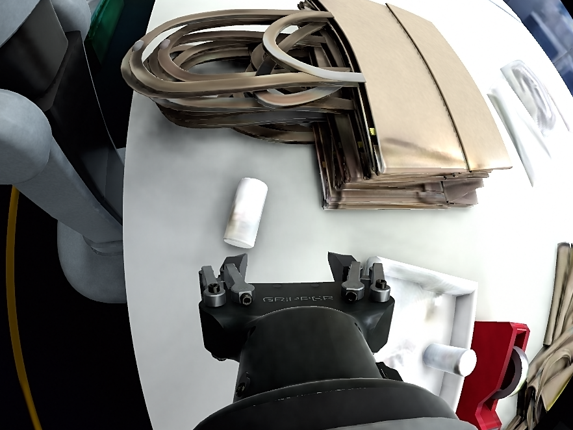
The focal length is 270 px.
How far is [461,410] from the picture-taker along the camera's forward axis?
11.36 inches

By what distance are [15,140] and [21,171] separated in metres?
0.06

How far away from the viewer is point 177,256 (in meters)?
0.30

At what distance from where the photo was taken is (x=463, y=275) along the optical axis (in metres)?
0.37

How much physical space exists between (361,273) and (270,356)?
0.11 m

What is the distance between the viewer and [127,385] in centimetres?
81.8

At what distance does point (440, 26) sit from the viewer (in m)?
0.61

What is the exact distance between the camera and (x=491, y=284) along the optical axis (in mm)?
380

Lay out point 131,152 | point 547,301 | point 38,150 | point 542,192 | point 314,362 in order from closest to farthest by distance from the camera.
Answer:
point 314,362 → point 38,150 → point 131,152 → point 547,301 → point 542,192

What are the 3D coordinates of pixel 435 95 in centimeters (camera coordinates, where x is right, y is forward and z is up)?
(21.3, 32.0, 17.0)

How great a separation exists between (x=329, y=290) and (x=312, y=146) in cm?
28.0

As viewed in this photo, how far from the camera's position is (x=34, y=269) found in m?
0.84

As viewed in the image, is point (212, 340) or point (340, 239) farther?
point (340, 239)

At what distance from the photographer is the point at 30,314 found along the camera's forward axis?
0.78 m

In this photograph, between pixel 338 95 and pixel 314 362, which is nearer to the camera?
pixel 314 362

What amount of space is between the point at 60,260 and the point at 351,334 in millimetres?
1008

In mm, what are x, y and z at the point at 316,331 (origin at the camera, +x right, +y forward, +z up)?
(9, 75, -34)

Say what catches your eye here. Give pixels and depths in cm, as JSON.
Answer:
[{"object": "tote", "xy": [402, 119], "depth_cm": 28.5}, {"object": "folded white sheet", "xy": [510, 110], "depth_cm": 51.8}, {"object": "white cylinder", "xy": [249, 198], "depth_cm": 30.0}]
